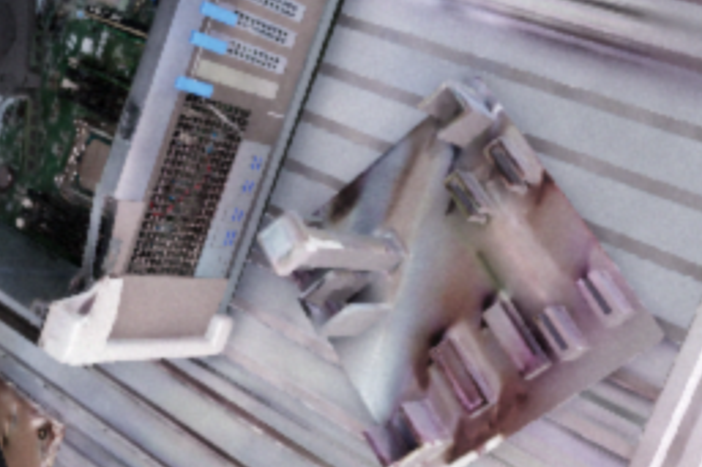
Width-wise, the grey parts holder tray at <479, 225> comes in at 206 mm.
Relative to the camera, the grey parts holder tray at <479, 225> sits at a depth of 683 mm.
